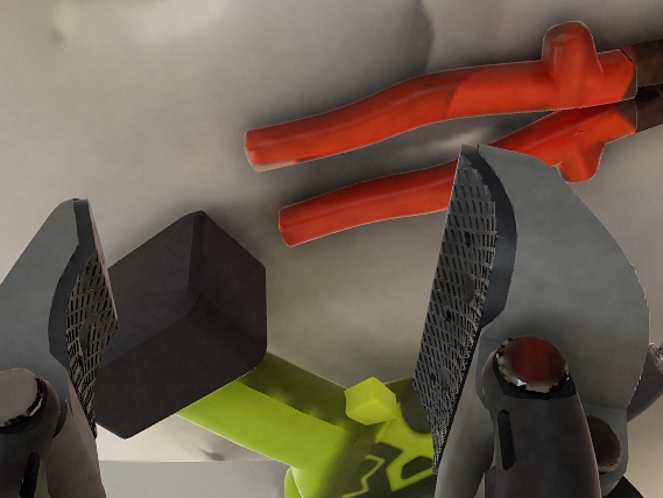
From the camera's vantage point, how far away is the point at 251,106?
0.831 feet

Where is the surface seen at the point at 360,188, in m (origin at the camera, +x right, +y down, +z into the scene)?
(0.011, -0.024, 0.272)

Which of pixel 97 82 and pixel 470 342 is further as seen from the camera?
pixel 97 82

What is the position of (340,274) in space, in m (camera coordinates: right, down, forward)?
(0.004, 0.011, 0.313)

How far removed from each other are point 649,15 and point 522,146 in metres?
0.059

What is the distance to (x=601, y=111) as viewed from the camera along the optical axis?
25.0cm

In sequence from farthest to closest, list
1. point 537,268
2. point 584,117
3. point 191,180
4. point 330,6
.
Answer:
1. point 191,180
2. point 584,117
3. point 330,6
4. point 537,268

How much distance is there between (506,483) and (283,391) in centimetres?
23.3

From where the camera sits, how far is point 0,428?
0.078m

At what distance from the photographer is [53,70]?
0.237 m

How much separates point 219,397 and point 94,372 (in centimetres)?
17.4

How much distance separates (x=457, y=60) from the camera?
0.248m

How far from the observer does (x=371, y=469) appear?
327 mm

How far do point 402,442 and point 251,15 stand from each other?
0.195 m

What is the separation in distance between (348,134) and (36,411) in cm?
17.9

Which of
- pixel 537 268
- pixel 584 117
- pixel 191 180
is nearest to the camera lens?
pixel 537 268

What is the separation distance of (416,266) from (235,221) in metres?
0.084

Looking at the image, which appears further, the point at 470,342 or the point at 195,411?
the point at 195,411

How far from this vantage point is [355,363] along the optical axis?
355 millimetres

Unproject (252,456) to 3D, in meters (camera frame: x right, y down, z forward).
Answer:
(-0.046, 0.120, 0.404)

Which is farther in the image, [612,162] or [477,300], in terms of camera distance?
[612,162]

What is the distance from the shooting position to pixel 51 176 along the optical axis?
26.6 centimetres

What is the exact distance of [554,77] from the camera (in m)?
0.238
